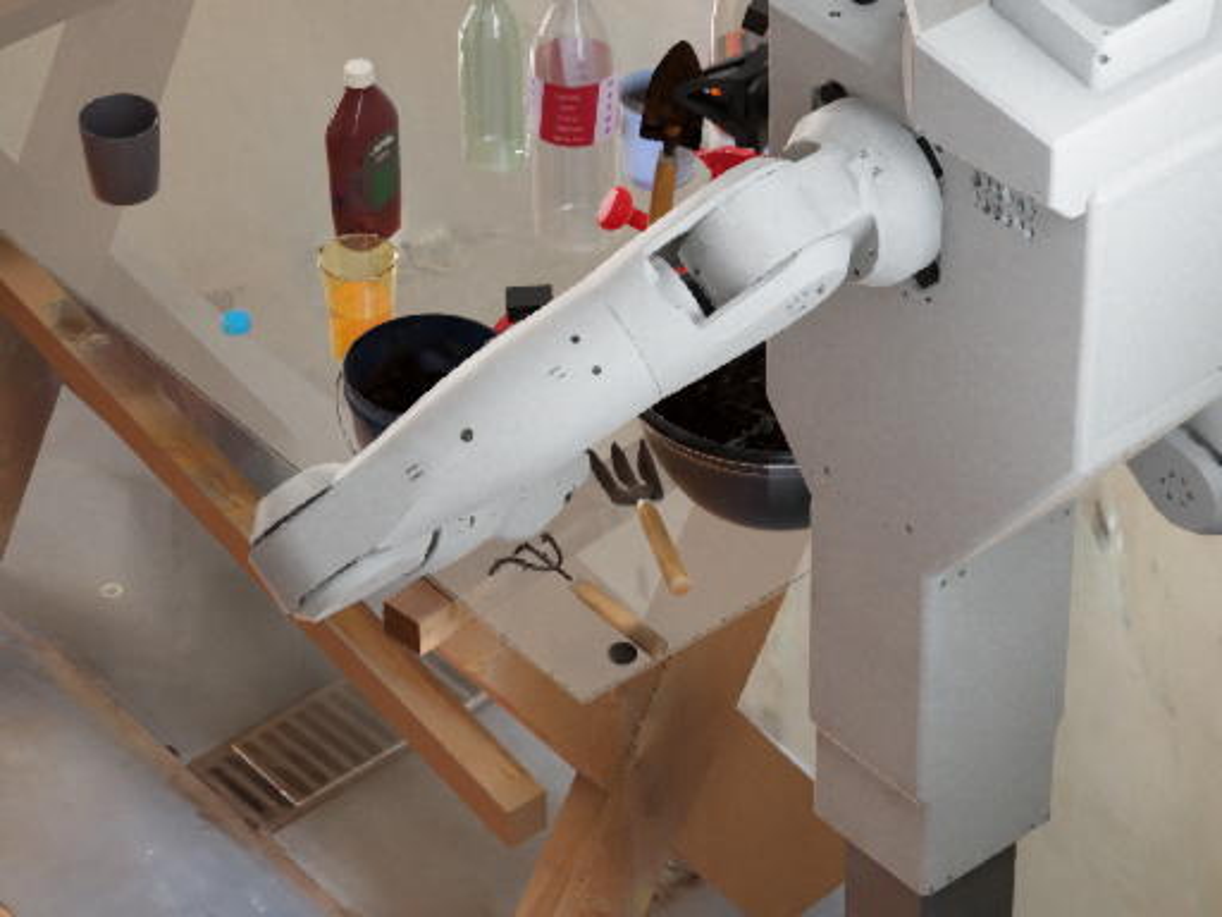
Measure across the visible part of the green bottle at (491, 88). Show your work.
Real span ≈ 7.2 cm
Edge pixels: (458, 89), (527, 87)
Apparent span = √((527 − 458)² + (89 − 87)²) = 69 px
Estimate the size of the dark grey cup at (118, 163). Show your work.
Real span ≈ 11.8 cm
Edge pixels: (118, 93), (118, 204)
Apparent span = 204 − 93 = 111 px
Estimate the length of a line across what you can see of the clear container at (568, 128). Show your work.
Real span ≈ 9.1 cm
Edge pixels: (530, 130), (620, 127)
Apparent span = √((620 − 530)² + (130 − 127)²) = 90 px
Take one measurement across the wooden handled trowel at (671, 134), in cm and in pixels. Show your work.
Real span ≈ 5.9 cm
Edge pixels: (639, 134), (701, 134)
Apparent span = 701 − 639 = 62 px
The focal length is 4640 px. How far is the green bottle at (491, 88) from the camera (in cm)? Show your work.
Distance = focal length × real span / apparent span = 4640 × 7.2 / 69 = 484.2 cm
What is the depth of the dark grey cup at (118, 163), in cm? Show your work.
Distance = focal length × real span / apparent span = 4640 × 11.8 / 111 = 493.3 cm
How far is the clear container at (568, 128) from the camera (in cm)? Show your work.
Distance = focal length × real span / apparent span = 4640 × 9.1 / 90 = 469.2 cm
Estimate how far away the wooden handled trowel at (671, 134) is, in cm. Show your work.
Distance = focal length × real span / apparent span = 4640 × 5.9 / 62 = 441.5 cm
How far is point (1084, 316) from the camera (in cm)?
365.3
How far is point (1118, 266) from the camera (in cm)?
364.5
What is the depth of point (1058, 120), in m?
3.54
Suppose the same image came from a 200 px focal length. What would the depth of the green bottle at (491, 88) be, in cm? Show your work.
Distance = focal length × real span / apparent span = 200 × 7.2 / 69 = 20.9 cm
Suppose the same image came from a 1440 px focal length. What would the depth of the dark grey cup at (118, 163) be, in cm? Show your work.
Distance = focal length × real span / apparent span = 1440 × 11.8 / 111 = 153.1 cm
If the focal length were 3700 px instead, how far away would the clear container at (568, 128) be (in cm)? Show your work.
Distance = focal length × real span / apparent span = 3700 × 9.1 / 90 = 374.1 cm
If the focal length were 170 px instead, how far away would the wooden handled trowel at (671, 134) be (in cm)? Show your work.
Distance = focal length × real span / apparent span = 170 × 5.9 / 62 = 16.2 cm
